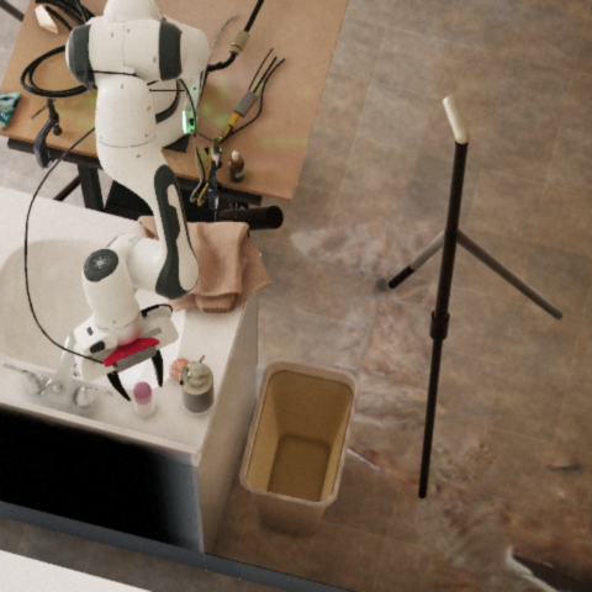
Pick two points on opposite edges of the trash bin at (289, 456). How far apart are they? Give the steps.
True size ~ 21.7 cm
Edges: (249, 436), (345, 457)
Size in pixels = sqrt((345 - 249)**2 + (457 - 436)**2) = 98 px
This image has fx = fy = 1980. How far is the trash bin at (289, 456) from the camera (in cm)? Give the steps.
Distance from the camera = focal length * true size / size in pixels = 1980 * 21.7 / 98 = 438.4 cm
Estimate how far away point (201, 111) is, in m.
4.23
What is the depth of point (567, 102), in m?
5.16
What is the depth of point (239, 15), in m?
4.31
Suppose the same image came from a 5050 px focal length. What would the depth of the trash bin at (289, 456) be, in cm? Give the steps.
Distance from the camera = focal length * true size / size in pixels = 5050 * 21.7 / 98 = 1118.2 cm
